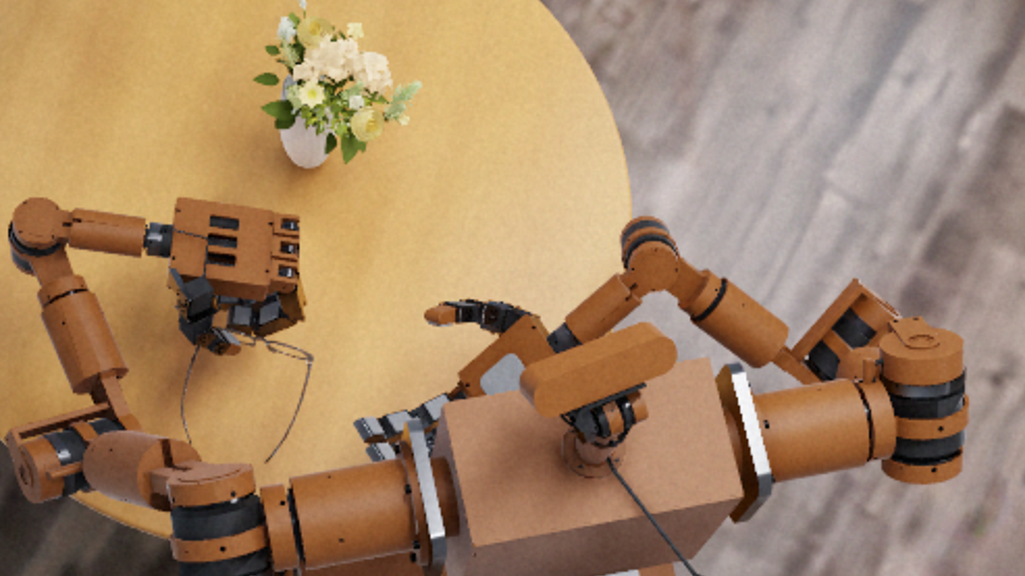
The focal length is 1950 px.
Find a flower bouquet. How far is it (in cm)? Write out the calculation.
Pixel: (335, 57)
Edges: (264, 46), (407, 124)
Apparent size = √((407 - 264)² + (124 - 46)²) = 163 px
Actual size ≈ 21.8 cm
Distance from the camera = focal length × actual size / apparent size = 1950 × 21.8 / 163 = 260.8 cm
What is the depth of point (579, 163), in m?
2.811
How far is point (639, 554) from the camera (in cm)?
224.9
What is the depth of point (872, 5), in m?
3.788
